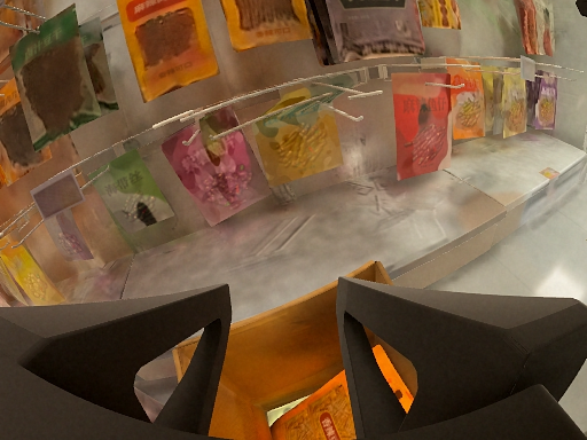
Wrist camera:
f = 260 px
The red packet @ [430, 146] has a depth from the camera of 48.2 cm.
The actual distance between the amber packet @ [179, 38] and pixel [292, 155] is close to 31.0 cm.
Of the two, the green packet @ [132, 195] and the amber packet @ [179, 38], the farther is the green packet.
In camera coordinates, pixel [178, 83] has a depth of 39.4 cm.
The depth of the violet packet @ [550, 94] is 52.8 cm.
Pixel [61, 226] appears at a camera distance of 44.1 cm.
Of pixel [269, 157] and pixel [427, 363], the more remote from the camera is pixel [269, 157].
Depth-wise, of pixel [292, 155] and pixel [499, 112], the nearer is pixel [292, 155].
